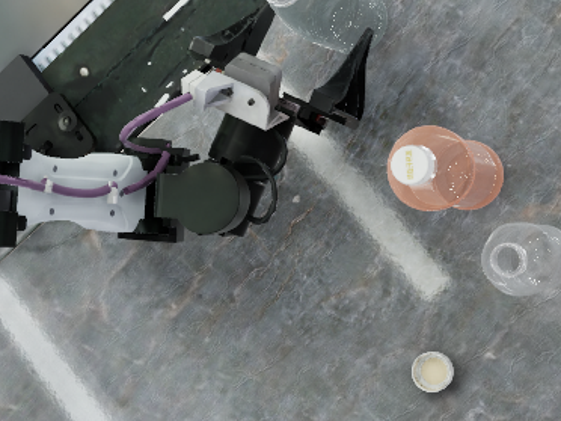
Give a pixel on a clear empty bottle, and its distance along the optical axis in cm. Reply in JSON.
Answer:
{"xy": [546, 249], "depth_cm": 116.0}

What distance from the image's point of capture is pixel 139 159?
48.07 inches

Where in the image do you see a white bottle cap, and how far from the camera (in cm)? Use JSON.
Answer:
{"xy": [410, 165], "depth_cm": 110.9}

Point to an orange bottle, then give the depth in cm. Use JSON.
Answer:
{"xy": [478, 174], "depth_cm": 121.1}

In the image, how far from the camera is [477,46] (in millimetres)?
1320

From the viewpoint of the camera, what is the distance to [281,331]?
54.17 inches

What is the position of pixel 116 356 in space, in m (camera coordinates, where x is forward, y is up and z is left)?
(1.431, -0.141, 0.157)

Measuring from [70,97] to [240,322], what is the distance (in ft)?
0.92

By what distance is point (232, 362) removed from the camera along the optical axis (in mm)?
1391

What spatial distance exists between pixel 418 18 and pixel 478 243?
0.21 metres

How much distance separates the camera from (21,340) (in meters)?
1.47

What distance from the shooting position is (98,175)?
3.822ft

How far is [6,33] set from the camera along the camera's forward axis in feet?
4.84

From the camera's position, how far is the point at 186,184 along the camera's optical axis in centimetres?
117.1

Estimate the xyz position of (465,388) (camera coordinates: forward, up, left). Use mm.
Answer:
(1319, -156, -162)
